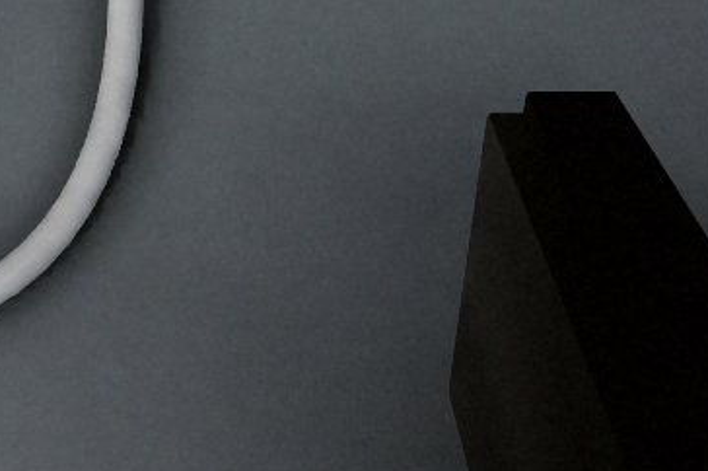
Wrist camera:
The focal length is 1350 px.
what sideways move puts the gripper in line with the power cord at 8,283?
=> Left 2.8 cm.
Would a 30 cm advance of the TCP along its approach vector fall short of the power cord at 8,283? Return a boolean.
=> False
